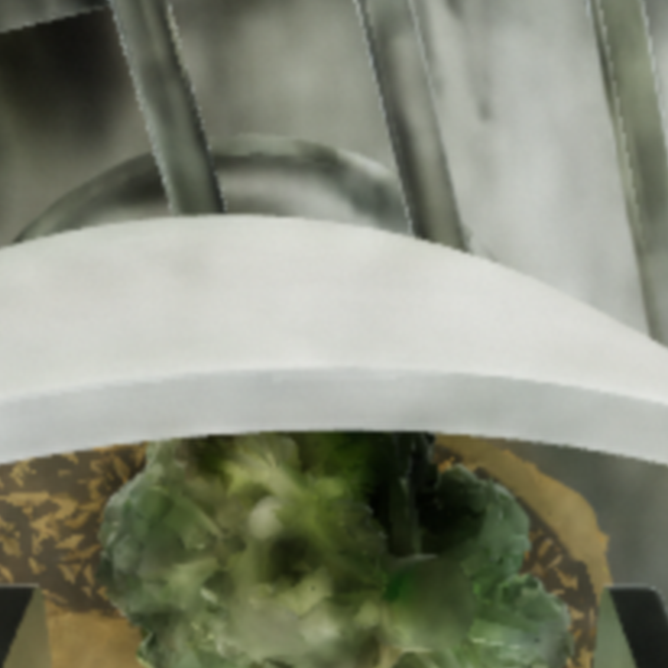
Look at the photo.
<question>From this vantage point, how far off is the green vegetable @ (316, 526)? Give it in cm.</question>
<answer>15.3 cm from the camera.</answer>
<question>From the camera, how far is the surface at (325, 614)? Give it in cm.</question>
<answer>The depth is 15.0 cm.</answer>
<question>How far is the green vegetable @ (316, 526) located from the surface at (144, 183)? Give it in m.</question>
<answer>Somewhere around 0.103 m.</answer>
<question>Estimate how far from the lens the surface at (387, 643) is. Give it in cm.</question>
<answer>Depth: 15.4 cm.</answer>
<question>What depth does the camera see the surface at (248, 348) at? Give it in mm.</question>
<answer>About 75 mm.</answer>
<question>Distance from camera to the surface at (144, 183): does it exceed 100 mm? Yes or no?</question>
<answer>yes</answer>
